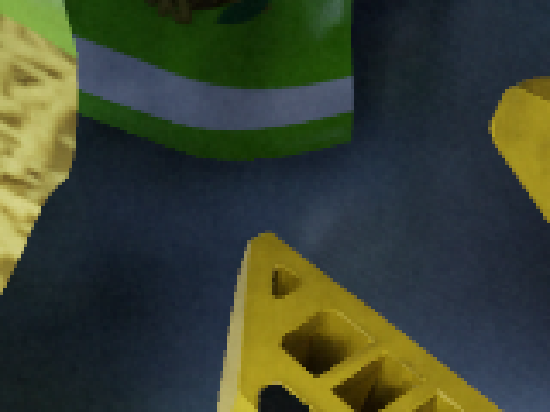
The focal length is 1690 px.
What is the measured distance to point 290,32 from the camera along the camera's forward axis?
0.45 metres

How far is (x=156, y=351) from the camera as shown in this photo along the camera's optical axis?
0.45 m

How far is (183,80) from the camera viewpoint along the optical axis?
1.531 feet

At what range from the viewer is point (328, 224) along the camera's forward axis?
1.583ft

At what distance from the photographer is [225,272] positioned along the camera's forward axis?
0.47 m

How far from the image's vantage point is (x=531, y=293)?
0.47 meters

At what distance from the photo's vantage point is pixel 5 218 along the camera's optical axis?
23.1cm

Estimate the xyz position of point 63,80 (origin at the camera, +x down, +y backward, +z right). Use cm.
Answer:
(-1.5, -20.1, -2.5)

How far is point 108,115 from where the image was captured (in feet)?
1.63

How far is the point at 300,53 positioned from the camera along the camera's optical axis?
46.0 cm
